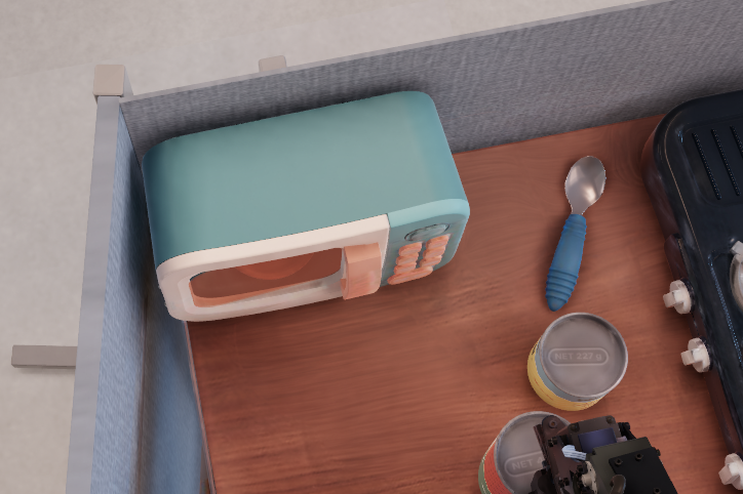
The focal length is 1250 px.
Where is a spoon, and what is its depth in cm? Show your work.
Pixel: (559, 287)
Endpoints: (560, 308), (590, 155)
Span in the image = sqrt((590 - 560)^2 + (308 - 155)^2) = 156 px
Physical span: about 13.5 cm
Distance = focal length * physical span / span in the image = 1250 * 13.5 / 156 = 108.2 cm
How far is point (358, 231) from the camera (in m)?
0.876
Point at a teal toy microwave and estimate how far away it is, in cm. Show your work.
Pixel: (312, 174)
Endpoints: (152, 240), (459, 177)
Span in the image = sqrt((459 - 152)^2 + (240 - 177)^2) = 313 px
Physical span: about 22.5 cm
Distance = focal length * physical span / span in the image = 1250 * 22.5 / 313 = 89.9 cm
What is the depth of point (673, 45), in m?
0.951
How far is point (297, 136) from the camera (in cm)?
90.3
